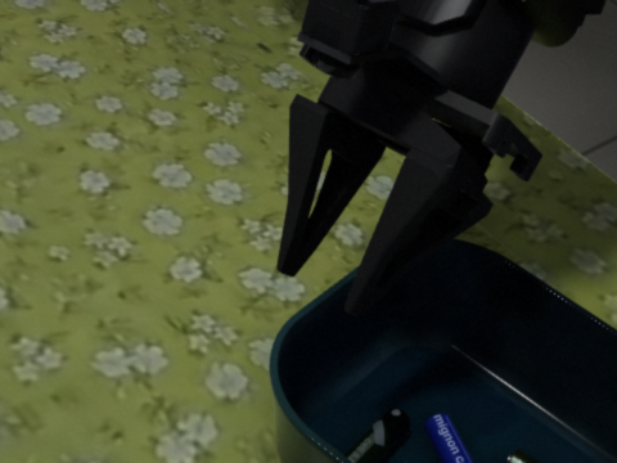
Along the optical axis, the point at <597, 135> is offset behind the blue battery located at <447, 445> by 161.3 centimetres.
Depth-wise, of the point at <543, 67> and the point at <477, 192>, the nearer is the point at <477, 192>.
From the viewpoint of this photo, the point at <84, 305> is 58.5 centimetres away.
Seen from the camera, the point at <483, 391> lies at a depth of 59.2 centimetres.
